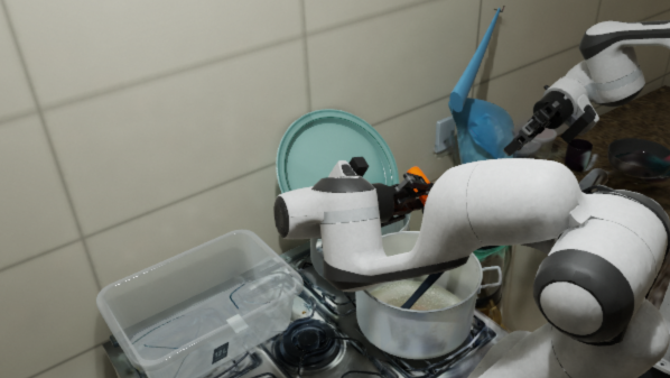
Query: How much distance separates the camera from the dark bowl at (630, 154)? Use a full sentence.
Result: The distance from the camera to the dark bowl at (630, 154) is 2.19 metres.
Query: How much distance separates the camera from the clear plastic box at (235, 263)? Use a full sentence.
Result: The distance from the camera to the clear plastic box at (235, 263) is 1.53 metres.
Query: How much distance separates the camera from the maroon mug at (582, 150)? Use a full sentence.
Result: The distance from the camera to the maroon mug at (582, 150) is 2.06 metres.
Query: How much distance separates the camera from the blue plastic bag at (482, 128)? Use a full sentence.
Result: The distance from the camera to the blue plastic bag at (482, 128) is 1.74 metres.
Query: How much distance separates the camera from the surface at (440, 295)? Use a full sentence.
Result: The distance from the camera to the surface at (440, 295) is 1.47 metres.
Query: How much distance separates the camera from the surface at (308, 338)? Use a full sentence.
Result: The distance from the camera to the surface at (308, 338) is 1.39 metres.
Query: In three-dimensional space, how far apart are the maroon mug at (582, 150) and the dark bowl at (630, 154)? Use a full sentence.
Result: As the crow flies, the maroon mug at (582, 150) to the dark bowl at (630, 154) is 0.26 metres.
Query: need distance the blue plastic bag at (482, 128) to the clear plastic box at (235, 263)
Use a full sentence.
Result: Going straight from the blue plastic bag at (482, 128) to the clear plastic box at (235, 263) covers 0.79 metres.
